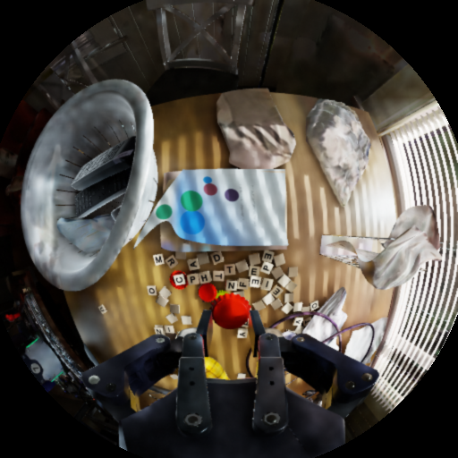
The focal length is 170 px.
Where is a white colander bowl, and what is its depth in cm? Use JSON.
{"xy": [112, 107], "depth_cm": 14.8}
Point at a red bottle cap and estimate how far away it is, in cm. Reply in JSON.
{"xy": [233, 311], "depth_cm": 12.2}
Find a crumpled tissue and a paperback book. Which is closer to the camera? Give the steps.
Crumpled tissue: at (414, 241), depth ≈ 9.9 cm
Paperback book: at (205, 195), depth ≈ 24.9 cm
Depths: 9.9 < 24.9
Answer: crumpled tissue
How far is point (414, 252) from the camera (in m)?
0.105
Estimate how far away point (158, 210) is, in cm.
22.8
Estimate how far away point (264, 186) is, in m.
0.252
